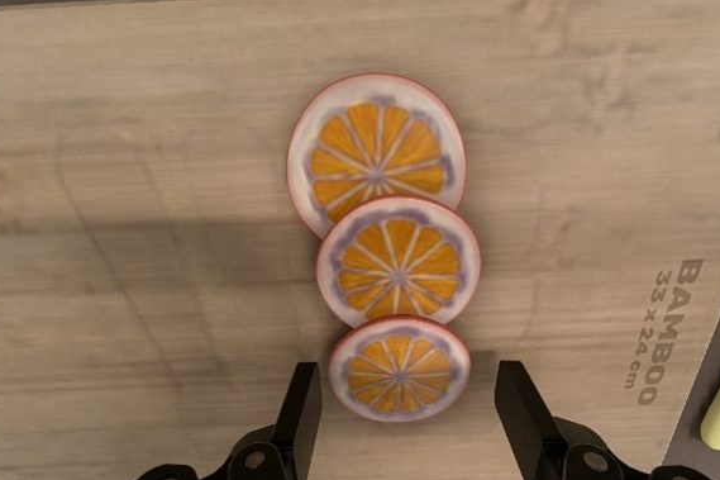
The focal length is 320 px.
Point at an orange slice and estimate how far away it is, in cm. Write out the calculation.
Pixel: (429, 374)
Edge pixels: (327, 367), (470, 367)
Size in pixels = 470 − 327 = 143 px
Actual size ≈ 5.5 cm
Depth = focal length × actual size ÷ size in pixels = 320 × 5.5 ÷ 143 = 12.3 cm
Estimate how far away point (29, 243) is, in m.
0.111
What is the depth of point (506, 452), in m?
0.153
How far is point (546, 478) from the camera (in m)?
0.088
